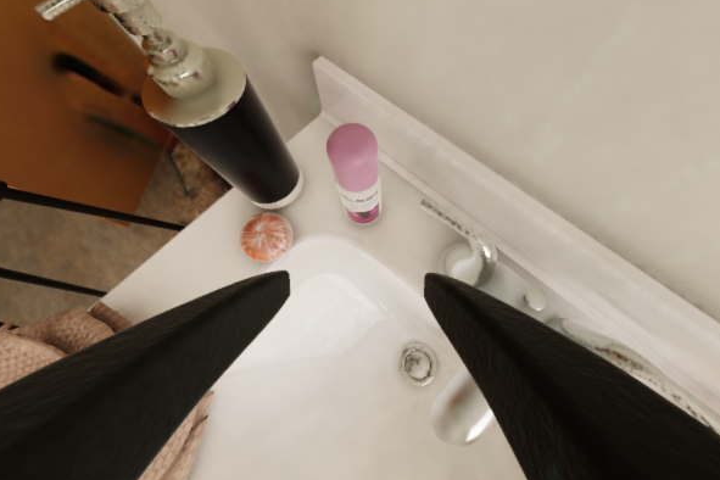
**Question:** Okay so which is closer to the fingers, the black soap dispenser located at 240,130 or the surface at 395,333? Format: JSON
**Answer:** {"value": "black soap dispenser located at 240,130"}

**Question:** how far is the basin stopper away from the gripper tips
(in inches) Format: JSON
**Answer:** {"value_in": 11.3}

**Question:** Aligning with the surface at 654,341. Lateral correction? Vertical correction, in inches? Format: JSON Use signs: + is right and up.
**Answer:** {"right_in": 9.4, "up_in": -3.3}

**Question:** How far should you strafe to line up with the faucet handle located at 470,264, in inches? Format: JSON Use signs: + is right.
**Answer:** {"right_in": 3.2}

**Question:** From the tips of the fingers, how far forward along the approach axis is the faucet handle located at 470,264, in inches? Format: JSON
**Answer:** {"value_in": 3.4}

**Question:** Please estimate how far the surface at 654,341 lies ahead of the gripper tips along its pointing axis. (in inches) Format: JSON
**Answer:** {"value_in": 3.4}

